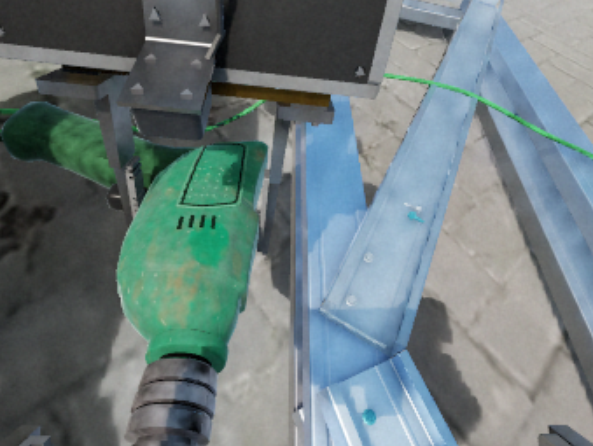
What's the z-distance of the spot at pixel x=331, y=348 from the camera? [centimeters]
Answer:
Roughly 31.0 centimeters
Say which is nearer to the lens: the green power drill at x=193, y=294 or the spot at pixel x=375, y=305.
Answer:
The green power drill at x=193, y=294
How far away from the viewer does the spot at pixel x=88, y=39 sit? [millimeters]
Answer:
Roughly 117 millimeters
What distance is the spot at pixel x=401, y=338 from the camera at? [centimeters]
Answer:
Roughly 29.0 centimeters
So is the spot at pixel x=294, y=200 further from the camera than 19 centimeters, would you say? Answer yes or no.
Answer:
Yes
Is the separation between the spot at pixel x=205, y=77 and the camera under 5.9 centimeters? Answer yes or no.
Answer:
No
